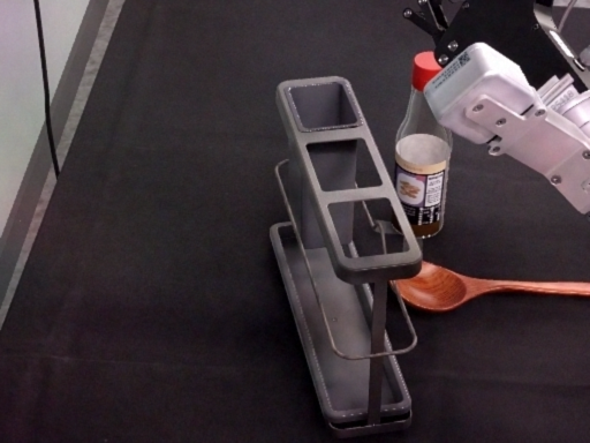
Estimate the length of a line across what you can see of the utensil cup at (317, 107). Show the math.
Real span ≈ 5.1 cm
Edges: (290, 110), (354, 103)
Span in the image = √((354 − 290)² + (110 − 103)²) = 64 px
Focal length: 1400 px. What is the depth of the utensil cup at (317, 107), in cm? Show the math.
Depth = focal length × real span ÷ span in the image = 1400 × 5.1 ÷ 64 = 111.6 cm
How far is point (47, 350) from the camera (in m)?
1.10
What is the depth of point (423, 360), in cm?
109.4
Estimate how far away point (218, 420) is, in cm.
104.1
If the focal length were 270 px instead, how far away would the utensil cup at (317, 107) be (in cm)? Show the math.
Depth = focal length × real span ÷ span in the image = 270 × 5.1 ÷ 64 = 21.5 cm
